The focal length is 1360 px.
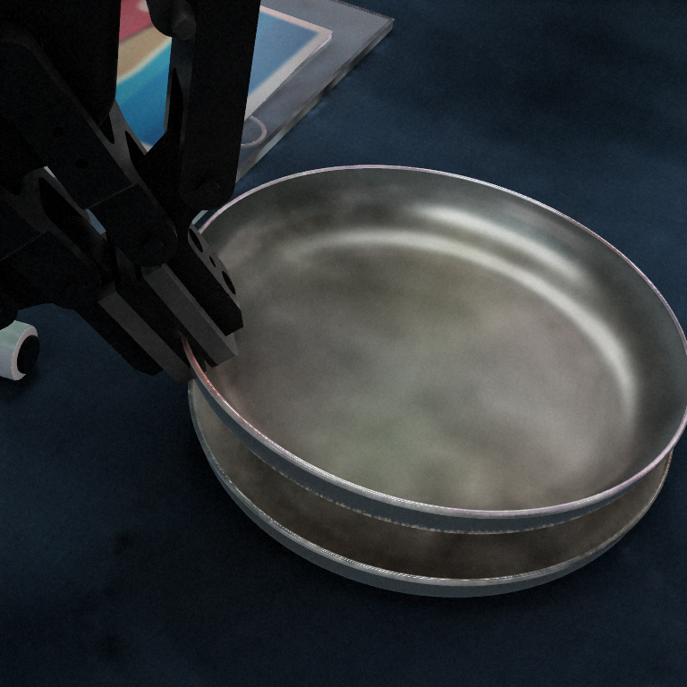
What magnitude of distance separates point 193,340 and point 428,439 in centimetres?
6.5

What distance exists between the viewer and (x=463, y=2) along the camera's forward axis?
0.58m

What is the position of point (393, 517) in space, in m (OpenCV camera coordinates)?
(0.011, 0.039, 0.304)

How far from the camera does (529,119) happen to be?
1.708ft

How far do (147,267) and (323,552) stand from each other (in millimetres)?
83

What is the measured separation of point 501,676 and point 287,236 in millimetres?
136

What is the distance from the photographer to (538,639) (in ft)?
1.13

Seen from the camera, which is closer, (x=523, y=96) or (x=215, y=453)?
(x=215, y=453)

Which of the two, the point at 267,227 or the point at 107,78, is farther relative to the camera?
the point at 267,227

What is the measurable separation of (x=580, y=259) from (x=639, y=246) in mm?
82

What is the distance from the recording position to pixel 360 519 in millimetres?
364

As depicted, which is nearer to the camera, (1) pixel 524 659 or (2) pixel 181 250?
(2) pixel 181 250

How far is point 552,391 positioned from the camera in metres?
0.36

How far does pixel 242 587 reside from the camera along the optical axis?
1.138 feet

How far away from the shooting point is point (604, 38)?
1.876 ft

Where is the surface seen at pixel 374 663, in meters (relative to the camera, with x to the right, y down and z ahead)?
(0.008, 0.079, 0.334)

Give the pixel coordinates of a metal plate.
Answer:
(348, 292)

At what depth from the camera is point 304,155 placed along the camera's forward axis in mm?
490
